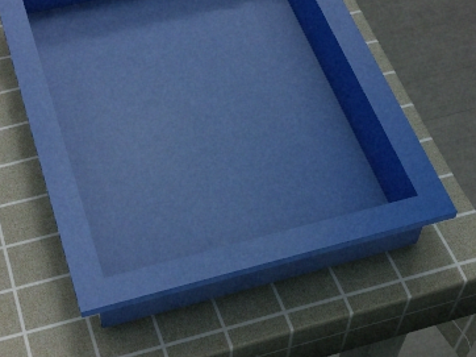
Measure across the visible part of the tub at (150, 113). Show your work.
Actual size ≈ 28.4 cm
Opposite edges: (35, 145), (371, 54)
Size in pixels = √((371 - 35)² + (145 - 54)²) = 348 px
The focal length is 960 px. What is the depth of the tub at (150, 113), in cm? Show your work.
Distance = focal length × actual size / size in pixels = 960 × 28.4 / 348 = 78.3 cm
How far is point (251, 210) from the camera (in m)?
0.777
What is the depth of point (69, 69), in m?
0.857
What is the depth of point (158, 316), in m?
0.730
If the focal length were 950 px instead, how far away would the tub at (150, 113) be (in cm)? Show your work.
Distance = focal length × actual size / size in pixels = 950 × 28.4 / 348 = 77.5 cm
